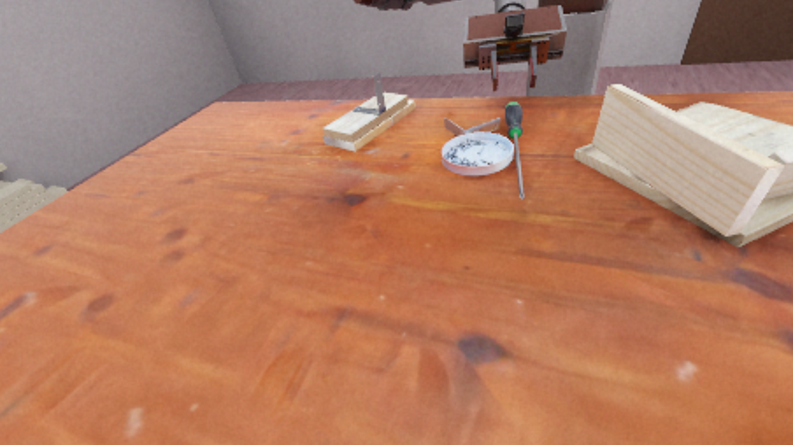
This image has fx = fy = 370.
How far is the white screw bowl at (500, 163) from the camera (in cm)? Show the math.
Real span ≈ 9.5 cm
Edges: (442, 154), (511, 154)
Apparent span = 511 - 442 = 69 px
Distance = focal length * real span / apparent span = 370 * 9.5 / 69 = 50.9 cm
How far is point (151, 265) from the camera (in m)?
0.46
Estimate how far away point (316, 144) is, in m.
0.64
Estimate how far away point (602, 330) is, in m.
0.29
